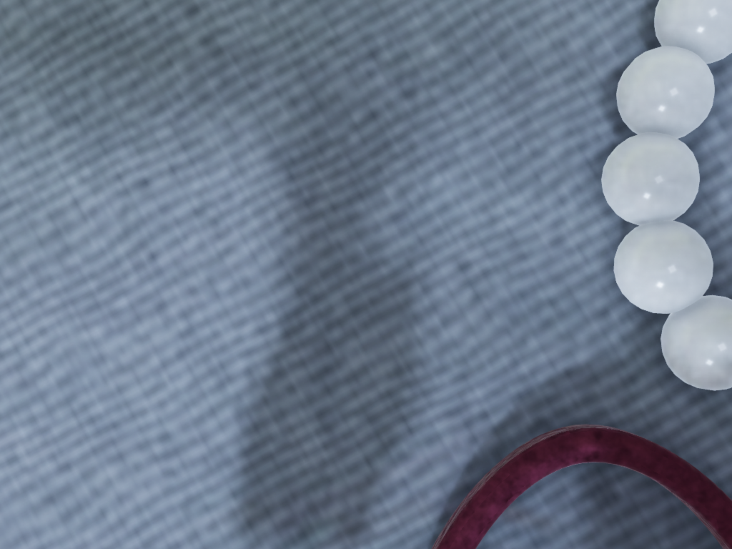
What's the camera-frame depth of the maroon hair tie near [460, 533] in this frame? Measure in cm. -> 9.4 centimeters
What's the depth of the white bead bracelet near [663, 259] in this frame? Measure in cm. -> 9.2 centimeters
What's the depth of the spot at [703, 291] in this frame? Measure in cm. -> 9.4 centimeters
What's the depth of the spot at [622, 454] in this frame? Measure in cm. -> 9.4 centimeters
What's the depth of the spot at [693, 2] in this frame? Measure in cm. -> 9.4 centimeters
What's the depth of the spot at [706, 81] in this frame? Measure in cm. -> 9.4 centimeters
